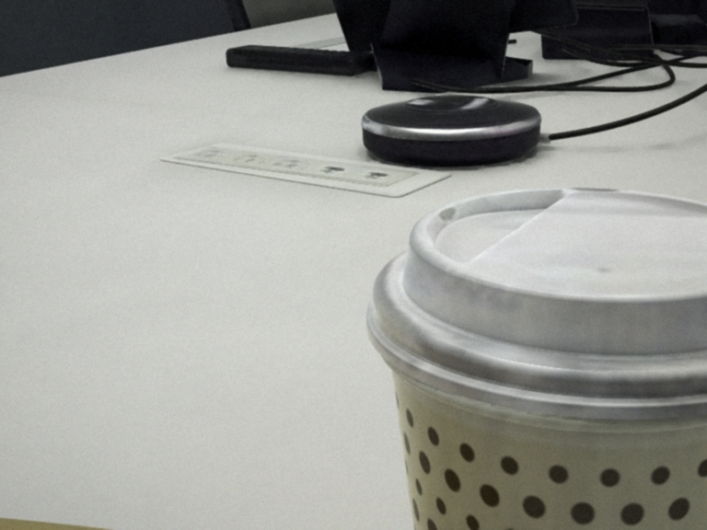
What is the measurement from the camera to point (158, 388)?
1.611 ft

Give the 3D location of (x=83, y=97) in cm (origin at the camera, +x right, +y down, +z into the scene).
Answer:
(-27.4, -16.9, 118.4)

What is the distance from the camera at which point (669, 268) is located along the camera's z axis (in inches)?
8.28

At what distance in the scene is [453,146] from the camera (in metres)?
0.84

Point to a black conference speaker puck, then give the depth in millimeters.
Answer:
(469, 138), 834 millimeters

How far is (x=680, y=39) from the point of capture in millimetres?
1365

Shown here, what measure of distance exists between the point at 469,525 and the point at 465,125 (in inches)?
25.24

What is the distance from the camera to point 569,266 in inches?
8.36

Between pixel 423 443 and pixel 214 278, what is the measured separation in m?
0.41

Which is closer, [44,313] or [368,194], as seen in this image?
[44,313]

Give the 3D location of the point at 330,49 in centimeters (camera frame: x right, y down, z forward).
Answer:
(-2.8, -27.2, 147.0)

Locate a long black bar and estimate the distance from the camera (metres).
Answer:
[306,57], 1.278 metres

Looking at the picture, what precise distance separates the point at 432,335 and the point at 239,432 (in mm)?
251

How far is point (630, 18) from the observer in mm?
1287

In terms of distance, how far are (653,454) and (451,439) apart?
3.6cm

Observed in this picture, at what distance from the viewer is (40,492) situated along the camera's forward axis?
409 millimetres

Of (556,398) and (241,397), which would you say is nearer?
(556,398)

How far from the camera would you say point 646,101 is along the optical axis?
1068 millimetres

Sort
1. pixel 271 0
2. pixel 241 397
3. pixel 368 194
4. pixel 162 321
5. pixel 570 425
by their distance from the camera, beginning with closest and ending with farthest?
pixel 570 425 < pixel 241 397 < pixel 162 321 < pixel 368 194 < pixel 271 0
